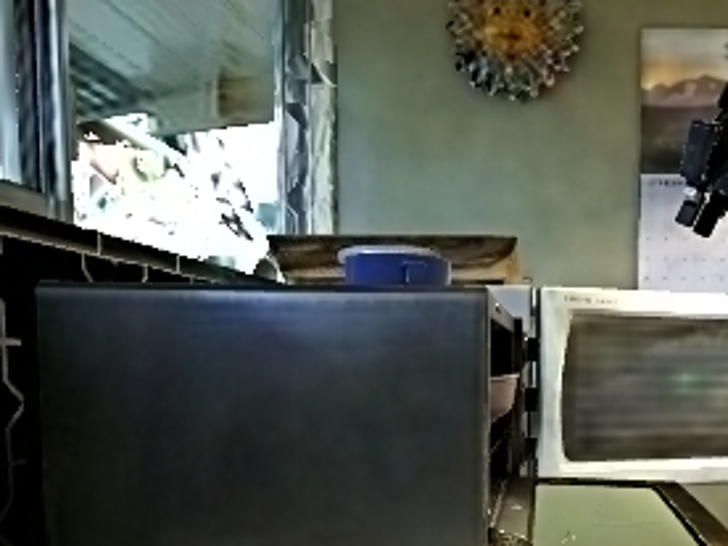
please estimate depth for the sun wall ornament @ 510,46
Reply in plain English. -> From the lens, the sun wall ornament @ 510,46 is about 5.1 feet away.
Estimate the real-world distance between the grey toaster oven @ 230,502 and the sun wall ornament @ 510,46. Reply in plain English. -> A straight line from the grey toaster oven @ 230,502 to the sun wall ornament @ 510,46 would be 4.3 feet long.
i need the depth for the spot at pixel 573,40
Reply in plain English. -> The spot at pixel 573,40 is at a depth of 5.1 feet.
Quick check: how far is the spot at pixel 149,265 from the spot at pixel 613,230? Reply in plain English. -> The distance separating the spot at pixel 149,265 and the spot at pixel 613,230 is roughly 3.3 feet.
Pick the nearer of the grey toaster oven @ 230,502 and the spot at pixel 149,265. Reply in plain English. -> Measured from the camera, the closer of the grey toaster oven @ 230,502 and the spot at pixel 149,265 is the grey toaster oven @ 230,502.
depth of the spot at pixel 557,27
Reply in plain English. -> Seen from the camera, the spot at pixel 557,27 lies at a depth of 5.1 feet.
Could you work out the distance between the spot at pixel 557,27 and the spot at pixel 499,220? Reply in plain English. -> The estimated distance from the spot at pixel 499,220 to the spot at pixel 557,27 is 1.4 feet.
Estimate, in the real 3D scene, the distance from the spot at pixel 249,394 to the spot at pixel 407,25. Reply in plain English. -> The direct distance between the spot at pixel 249,394 and the spot at pixel 407,25 works out to 4.5 feet.
